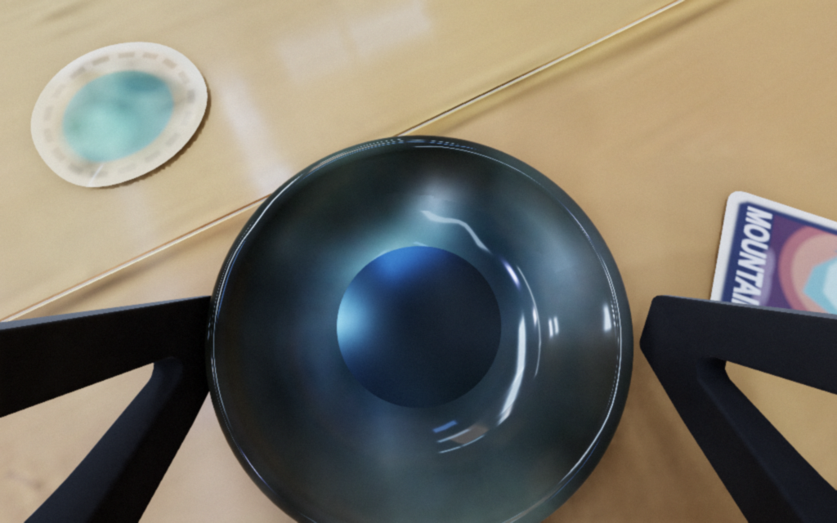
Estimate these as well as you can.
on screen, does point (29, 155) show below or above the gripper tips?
In the shot, point (29, 155) is above the gripper tips.

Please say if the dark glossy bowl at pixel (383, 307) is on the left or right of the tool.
Hmm, left.

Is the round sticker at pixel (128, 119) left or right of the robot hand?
From what I can see, left.

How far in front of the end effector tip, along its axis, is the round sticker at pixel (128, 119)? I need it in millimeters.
I'd say 64mm.

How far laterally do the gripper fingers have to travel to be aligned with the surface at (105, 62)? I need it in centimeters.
It comes to 13cm to the left.

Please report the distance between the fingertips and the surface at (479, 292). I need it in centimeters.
I'd put it at 2cm.

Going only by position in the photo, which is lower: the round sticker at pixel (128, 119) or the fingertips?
In the photo, the fingertips appear lower than the round sticker at pixel (128, 119).

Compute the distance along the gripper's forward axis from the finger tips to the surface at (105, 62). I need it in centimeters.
8cm from the fingertips.

